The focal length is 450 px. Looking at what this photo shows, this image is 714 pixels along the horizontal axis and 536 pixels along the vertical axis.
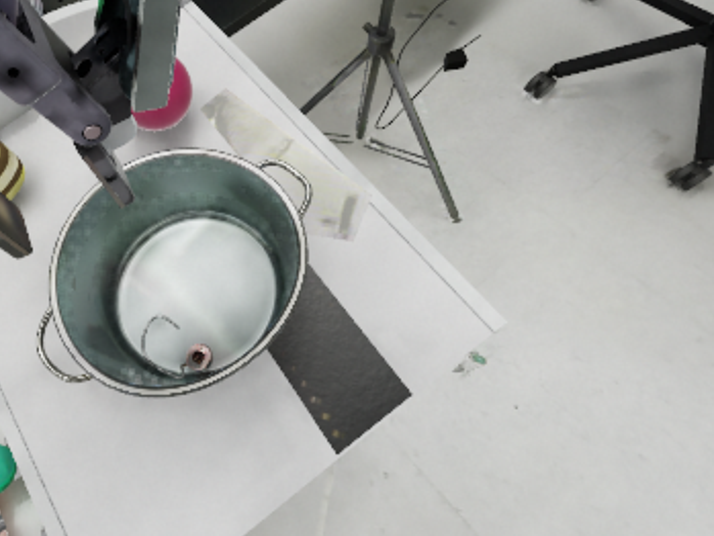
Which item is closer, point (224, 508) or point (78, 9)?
point (224, 508)

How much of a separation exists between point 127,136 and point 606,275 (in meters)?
1.24

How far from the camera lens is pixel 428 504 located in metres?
1.02

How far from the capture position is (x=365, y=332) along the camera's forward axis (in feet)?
0.82

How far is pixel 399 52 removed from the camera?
4.577 feet

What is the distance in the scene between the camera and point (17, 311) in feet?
0.73

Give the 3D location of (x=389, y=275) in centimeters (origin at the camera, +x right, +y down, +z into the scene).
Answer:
(0.9, 0.3, 26.2)

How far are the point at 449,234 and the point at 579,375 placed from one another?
0.38m

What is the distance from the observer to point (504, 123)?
1343mm

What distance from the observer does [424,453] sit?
41.43 inches

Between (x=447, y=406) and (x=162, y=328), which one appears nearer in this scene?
(x=162, y=328)

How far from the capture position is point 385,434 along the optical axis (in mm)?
1051

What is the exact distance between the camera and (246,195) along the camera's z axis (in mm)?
233

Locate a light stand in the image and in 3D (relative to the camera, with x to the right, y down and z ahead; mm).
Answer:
(383, 29), at (28, -468, 928)

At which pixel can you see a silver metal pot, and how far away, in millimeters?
(150, 252), 244 millimeters

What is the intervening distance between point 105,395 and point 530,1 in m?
1.63

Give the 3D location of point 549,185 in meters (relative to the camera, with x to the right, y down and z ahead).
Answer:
(0.402, -0.207, 1.295)

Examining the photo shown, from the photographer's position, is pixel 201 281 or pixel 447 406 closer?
pixel 201 281

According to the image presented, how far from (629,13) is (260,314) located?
1.61 metres
